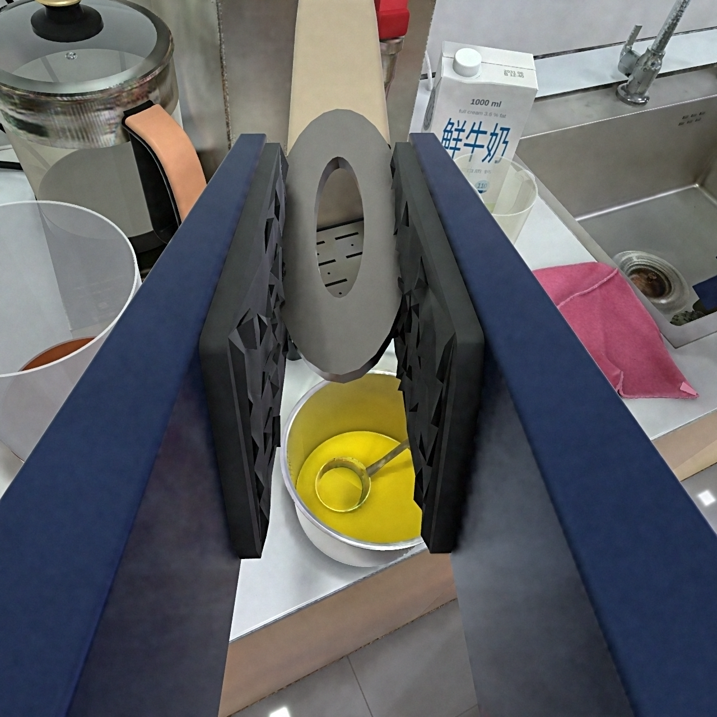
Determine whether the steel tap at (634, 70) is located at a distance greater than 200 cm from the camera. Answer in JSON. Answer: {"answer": false}
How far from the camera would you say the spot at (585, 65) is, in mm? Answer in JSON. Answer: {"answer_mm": 948}
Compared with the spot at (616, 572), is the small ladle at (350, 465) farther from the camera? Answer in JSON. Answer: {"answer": true}
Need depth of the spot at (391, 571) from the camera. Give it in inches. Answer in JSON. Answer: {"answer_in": 22.3}
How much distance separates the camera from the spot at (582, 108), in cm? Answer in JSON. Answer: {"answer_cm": 88.7}
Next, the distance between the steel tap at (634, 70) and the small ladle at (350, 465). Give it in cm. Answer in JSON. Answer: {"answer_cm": 78.3}
